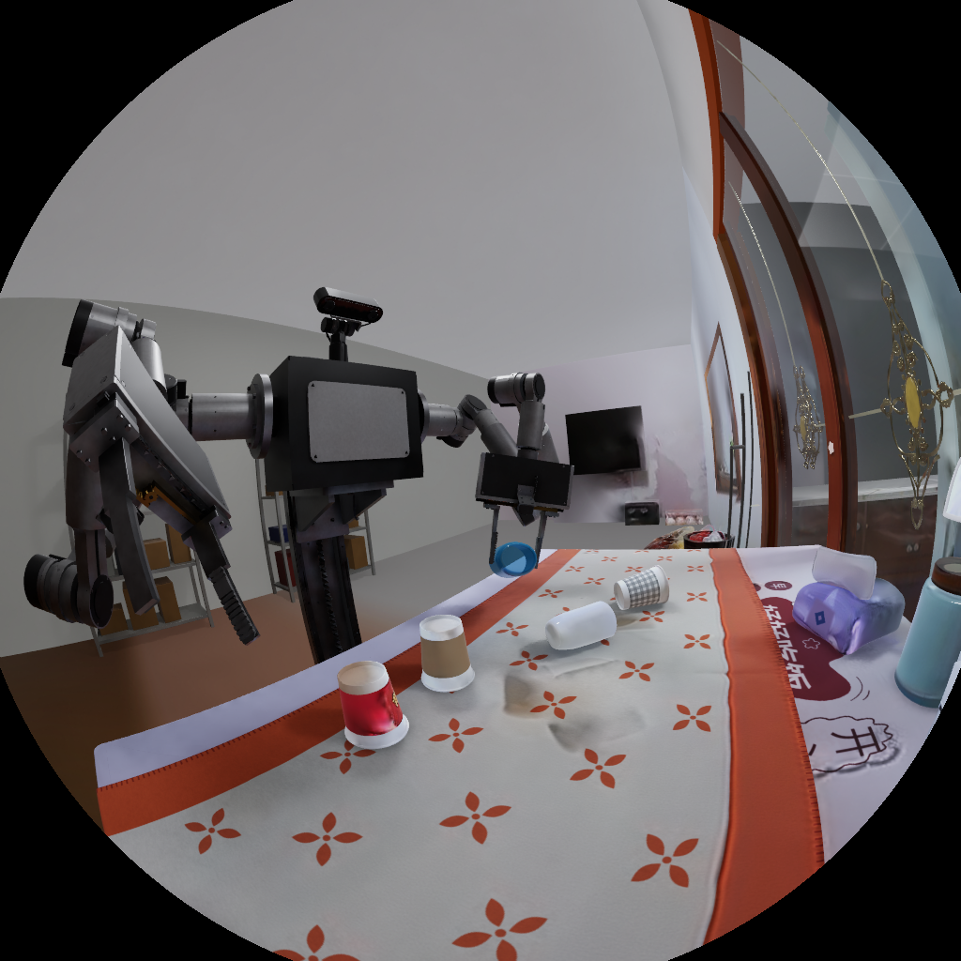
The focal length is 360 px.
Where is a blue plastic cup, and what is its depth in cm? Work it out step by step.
Location: (522, 564)
Edge pixels: (494, 559), (536, 559)
Span in the image = 536 - 494 = 42 px
Actual span ≈ 6.8 cm
Distance = focal length × actual span / span in the image = 360 × 6.8 / 42 = 58.3 cm
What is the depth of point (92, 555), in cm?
19.6
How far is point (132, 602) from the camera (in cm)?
8.6
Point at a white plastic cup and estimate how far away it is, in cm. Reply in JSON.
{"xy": [574, 626], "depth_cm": 45.3}
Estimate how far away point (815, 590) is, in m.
0.337
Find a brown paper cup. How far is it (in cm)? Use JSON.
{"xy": [445, 675], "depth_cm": 39.4}
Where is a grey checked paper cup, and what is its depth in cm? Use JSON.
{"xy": [640, 589], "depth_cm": 55.7}
